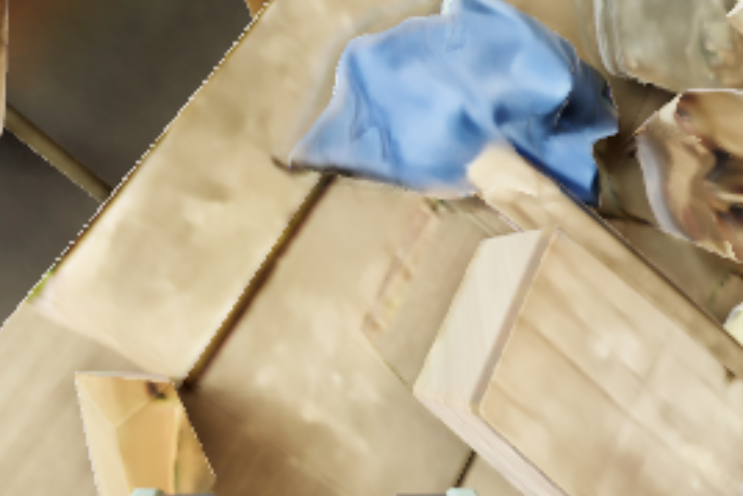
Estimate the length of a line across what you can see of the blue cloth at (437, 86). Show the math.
Physical size ~ 11.3 cm
Edge pixels: (338, 66), (620, 123)
Size in pixels = sqrt((620 - 338)**2 + (123 - 66)**2) = 288 px
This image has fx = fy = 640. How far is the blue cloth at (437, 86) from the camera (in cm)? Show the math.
Distance = focal length * physical size / size in pixels = 640 * 11.3 / 288 = 25.1 cm
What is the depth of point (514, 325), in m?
0.192
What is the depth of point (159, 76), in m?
1.116
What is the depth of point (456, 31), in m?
0.246
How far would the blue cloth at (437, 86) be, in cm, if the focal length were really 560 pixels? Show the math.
Distance = focal length * physical size / size in pixels = 560 * 11.3 / 288 = 22.0 cm
